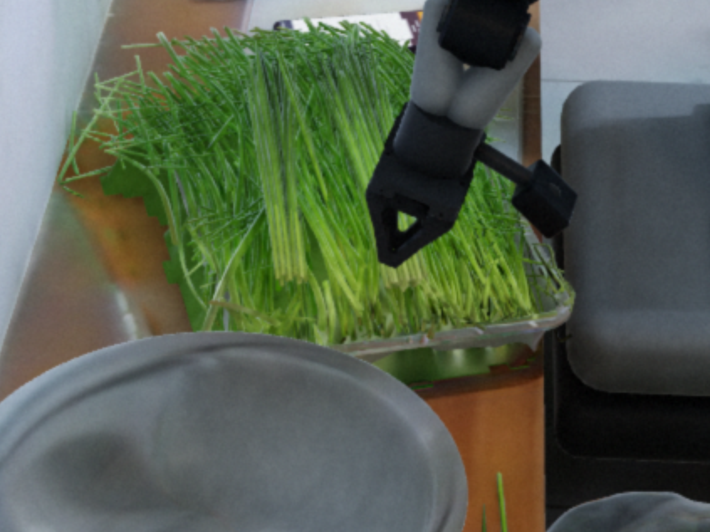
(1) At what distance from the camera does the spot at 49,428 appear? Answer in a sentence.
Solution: The depth is 5.3 feet.
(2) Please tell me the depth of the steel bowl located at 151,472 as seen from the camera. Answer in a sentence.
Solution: The camera is 5.5 feet from the steel bowl located at 151,472.
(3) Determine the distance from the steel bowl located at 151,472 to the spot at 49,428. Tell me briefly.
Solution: Around 0.3 feet.
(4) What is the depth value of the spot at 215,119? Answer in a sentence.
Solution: The spot at 215,119 sits about 6.5 feet away.
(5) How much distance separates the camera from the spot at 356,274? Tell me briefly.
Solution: About 5.8 feet.
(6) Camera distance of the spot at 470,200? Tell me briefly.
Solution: Roughly 6.2 feet.
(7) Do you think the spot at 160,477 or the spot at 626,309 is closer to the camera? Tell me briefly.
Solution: the spot at 160,477
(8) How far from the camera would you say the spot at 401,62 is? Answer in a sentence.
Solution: The camera is 6.7 feet from the spot at 401,62.
